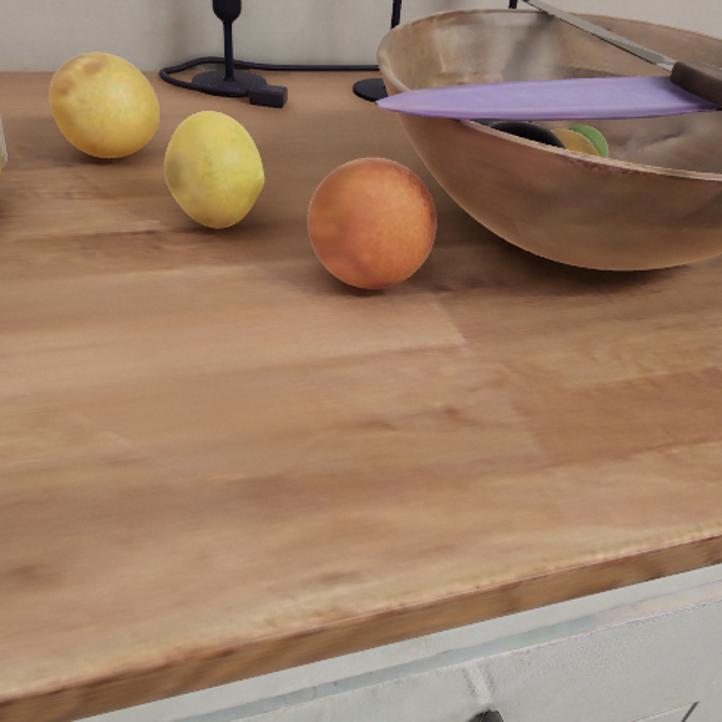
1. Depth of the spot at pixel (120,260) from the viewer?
448 mm
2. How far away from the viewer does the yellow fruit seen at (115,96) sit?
518 mm
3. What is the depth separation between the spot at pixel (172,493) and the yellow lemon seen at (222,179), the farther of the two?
145 mm
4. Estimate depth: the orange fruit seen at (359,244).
397 mm
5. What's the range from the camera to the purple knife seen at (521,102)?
397 mm
